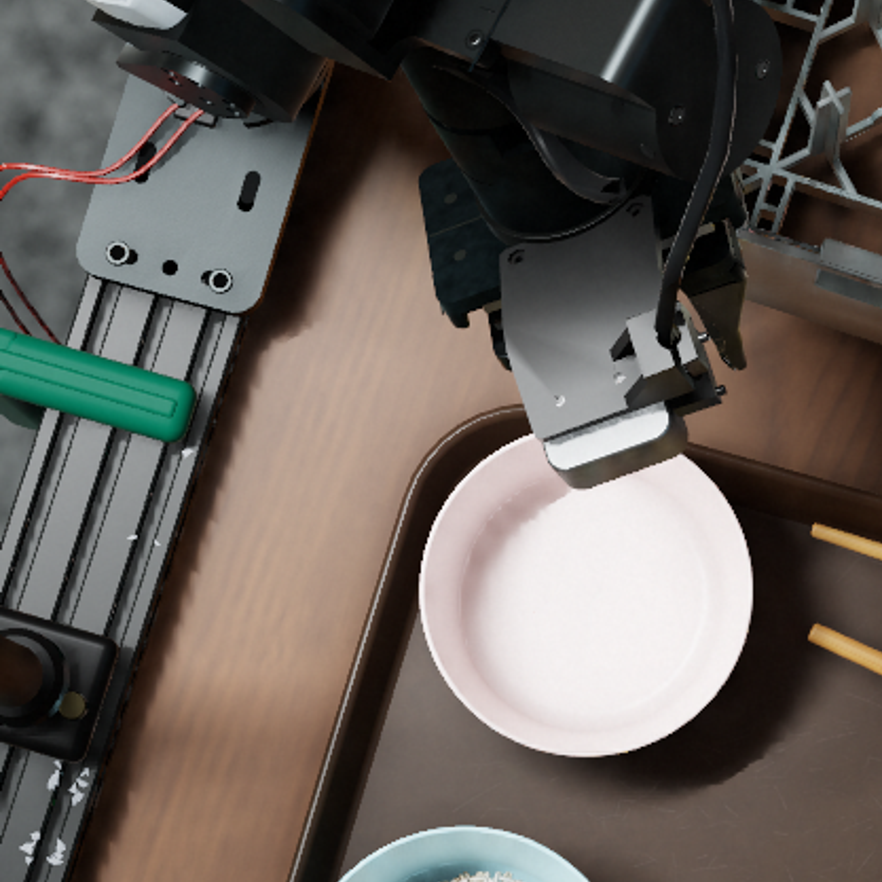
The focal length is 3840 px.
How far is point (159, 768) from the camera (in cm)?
141.3
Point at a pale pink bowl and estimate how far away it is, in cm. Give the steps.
Location: (512, 593)
Opposite edges: (420, 576), (748, 623)
Apparent size = sqrt((748 - 420)^2 + (623 - 576)^2) = 331 px
Physical size: about 11.9 cm
Distance from the camera = focal length * physical size / apparent size = 3840 * 11.9 / 331 = 138.1 cm
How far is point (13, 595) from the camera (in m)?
1.407
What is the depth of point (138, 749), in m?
1.414
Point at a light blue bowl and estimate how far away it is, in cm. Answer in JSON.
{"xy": [544, 870], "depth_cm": 138.3}
